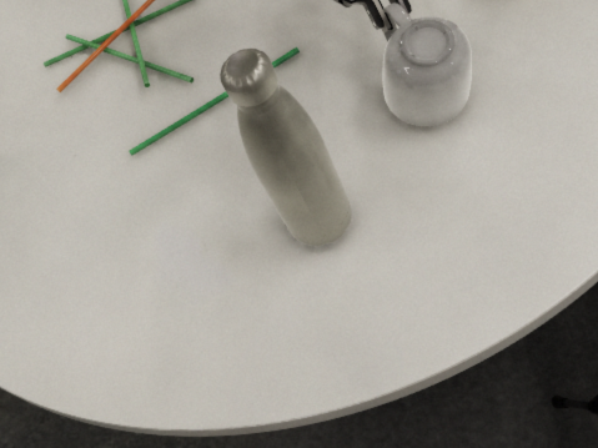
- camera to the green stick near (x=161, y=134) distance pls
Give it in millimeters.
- 869 mm
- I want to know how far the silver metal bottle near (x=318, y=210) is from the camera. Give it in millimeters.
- 670 mm
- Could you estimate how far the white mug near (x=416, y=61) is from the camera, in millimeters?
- 689 mm
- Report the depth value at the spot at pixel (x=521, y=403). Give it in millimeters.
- 1323 mm
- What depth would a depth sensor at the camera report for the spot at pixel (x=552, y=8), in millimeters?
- 805 mm
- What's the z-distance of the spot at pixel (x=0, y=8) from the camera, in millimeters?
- 1126 mm
